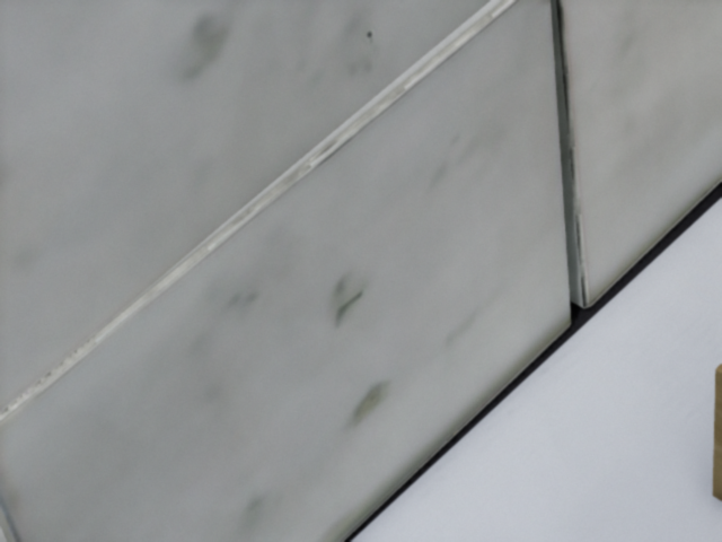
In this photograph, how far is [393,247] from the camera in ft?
1.992

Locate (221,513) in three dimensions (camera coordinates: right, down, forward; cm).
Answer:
(-5.2, 9.0, 59.9)

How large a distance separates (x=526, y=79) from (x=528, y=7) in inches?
1.27

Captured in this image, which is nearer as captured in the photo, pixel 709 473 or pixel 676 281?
pixel 709 473

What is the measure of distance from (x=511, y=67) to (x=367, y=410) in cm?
14.7

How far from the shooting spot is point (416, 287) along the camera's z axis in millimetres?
632

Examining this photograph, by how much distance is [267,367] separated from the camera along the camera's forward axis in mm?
580

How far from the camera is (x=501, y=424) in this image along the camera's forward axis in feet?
2.349

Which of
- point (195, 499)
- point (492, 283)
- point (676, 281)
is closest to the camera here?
point (195, 499)

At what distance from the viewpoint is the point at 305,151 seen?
0.545m

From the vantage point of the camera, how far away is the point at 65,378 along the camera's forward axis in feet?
1.643

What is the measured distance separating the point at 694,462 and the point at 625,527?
0.150 feet

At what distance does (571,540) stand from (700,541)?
53 mm

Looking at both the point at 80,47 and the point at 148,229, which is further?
the point at 148,229

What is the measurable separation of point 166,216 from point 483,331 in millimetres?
220

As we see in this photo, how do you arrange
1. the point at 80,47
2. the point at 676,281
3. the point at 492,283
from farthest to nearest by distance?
the point at 676,281
the point at 492,283
the point at 80,47

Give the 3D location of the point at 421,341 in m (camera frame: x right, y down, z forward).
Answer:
(0.024, 0.029, 0.653)

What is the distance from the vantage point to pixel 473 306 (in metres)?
0.672

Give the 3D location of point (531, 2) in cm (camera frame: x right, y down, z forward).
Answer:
(6.4, -10.1, 60.6)

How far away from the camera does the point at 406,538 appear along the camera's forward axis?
679 mm

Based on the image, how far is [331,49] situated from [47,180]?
4.62 inches

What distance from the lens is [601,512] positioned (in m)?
0.680
